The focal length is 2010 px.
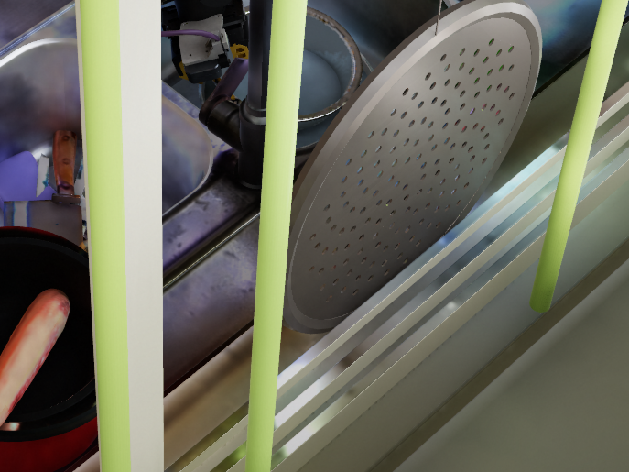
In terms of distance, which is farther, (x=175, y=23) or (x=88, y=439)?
(x=175, y=23)

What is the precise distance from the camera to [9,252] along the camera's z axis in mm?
2090

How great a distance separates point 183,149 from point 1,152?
0.795ft

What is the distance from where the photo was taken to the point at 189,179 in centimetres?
239.3

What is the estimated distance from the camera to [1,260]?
209.6 centimetres

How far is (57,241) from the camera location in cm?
210.0

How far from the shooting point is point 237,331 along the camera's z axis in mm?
2123

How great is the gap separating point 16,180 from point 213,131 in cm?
31.8

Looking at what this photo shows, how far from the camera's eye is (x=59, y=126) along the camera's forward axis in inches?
98.34

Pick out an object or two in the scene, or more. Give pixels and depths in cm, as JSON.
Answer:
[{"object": "purple sponge", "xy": [18, 183], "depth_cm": 245.1}, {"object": "carrot", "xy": [31, 346], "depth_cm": 200.0}, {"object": "dark faucet lever", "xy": [232, 73], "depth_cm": 225.6}]

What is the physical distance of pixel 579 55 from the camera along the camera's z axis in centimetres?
240.0

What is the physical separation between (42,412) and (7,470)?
86mm

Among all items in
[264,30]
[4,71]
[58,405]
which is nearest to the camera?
[58,405]

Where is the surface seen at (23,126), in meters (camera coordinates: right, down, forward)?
(-0.357, -0.134, 2.466)

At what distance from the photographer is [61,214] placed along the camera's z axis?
242.8 centimetres

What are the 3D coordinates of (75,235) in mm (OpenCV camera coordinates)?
(-286, -1, 2410)

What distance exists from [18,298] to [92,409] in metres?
0.210

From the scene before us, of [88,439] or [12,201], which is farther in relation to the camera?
[12,201]
